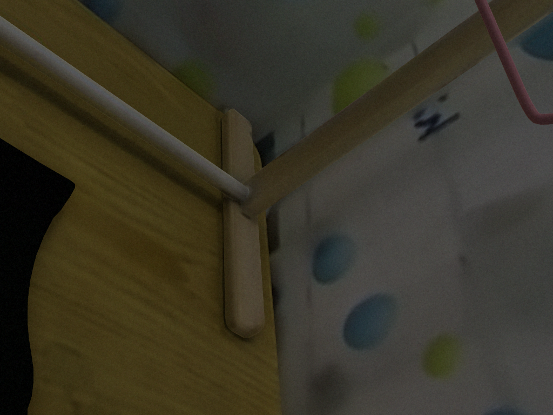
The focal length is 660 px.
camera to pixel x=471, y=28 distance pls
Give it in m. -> Maybe 0.389 m.
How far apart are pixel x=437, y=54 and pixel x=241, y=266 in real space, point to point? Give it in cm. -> My estimate is 17.9 cm.
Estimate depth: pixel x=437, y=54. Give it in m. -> Roughly 0.399 m.
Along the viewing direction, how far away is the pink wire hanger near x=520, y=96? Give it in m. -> Maybe 0.224 m.
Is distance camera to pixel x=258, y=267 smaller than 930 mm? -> Yes
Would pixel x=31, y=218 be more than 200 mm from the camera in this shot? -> Yes
